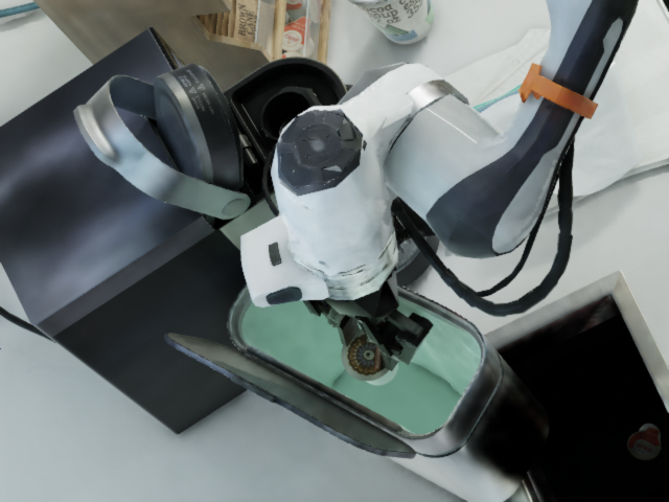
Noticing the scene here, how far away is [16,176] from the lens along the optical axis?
196.9 cm

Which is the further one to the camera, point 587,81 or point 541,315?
point 541,315

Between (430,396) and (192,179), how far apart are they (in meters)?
0.395

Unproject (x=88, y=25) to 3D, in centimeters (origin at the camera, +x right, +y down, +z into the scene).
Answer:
(-23.6, -21.6, 208.0)

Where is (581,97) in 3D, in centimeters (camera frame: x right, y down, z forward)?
(19.0, -11.8, 167.0)

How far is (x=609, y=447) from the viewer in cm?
235.3

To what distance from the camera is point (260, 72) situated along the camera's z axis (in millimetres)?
1966

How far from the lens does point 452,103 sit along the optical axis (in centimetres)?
171.9

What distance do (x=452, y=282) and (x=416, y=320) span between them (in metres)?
0.096

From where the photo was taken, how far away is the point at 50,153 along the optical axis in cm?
196.6

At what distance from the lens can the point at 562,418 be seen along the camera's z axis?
238.3cm

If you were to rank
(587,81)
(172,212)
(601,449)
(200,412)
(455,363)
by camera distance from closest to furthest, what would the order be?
(587,81) → (172,212) → (455,363) → (200,412) → (601,449)

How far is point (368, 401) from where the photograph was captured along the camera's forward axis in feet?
6.967

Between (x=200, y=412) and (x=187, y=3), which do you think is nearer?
(x=187, y=3)

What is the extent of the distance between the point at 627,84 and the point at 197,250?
0.505m

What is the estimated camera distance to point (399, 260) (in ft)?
6.994

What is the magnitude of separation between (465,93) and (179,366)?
0.418 meters

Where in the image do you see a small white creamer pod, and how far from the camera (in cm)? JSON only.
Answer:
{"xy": [648, 450], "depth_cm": 231.1}
